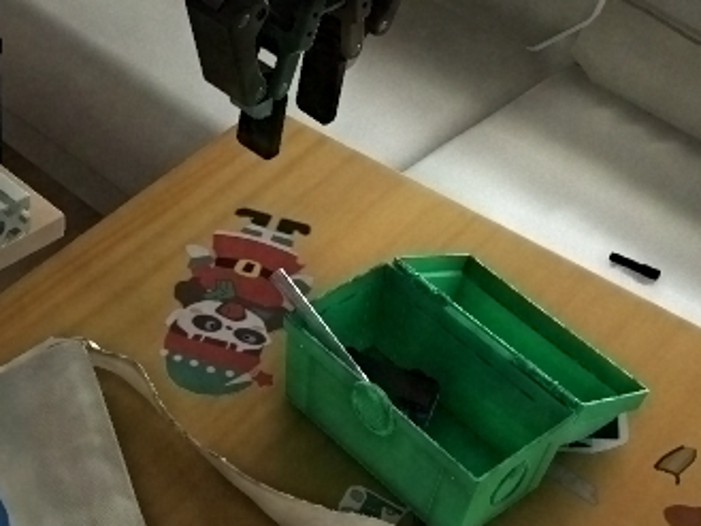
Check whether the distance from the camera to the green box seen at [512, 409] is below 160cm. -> Yep
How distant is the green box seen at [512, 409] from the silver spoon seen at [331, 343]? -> 10.0cm
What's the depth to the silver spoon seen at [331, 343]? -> 75.7cm
